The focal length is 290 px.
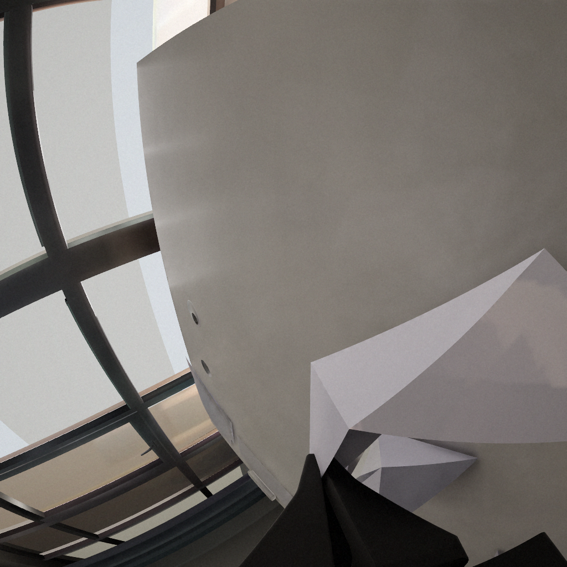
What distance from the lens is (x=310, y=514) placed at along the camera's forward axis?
0.059m

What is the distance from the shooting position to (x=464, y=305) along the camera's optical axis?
72mm

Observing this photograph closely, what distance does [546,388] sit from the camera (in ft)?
0.147

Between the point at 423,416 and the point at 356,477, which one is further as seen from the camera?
the point at 356,477

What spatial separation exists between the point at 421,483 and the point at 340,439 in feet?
0.600

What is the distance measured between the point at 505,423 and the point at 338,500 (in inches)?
1.89

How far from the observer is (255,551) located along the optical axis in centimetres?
4.3

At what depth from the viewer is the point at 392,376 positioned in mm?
62

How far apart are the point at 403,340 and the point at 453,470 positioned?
175mm

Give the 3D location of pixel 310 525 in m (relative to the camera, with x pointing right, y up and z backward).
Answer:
(0.006, -0.058, -0.053)

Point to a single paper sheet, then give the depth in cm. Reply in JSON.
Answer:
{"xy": [283, 493], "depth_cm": 67.7}

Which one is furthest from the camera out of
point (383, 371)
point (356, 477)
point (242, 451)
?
point (242, 451)

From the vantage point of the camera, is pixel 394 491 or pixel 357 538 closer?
pixel 357 538

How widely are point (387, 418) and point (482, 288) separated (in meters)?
0.053

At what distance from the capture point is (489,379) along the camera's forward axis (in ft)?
0.163

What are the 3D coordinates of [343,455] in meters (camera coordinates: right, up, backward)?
(0.029, -0.084, -0.123)

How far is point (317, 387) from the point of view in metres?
0.100

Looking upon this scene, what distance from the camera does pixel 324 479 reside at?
8.4 cm
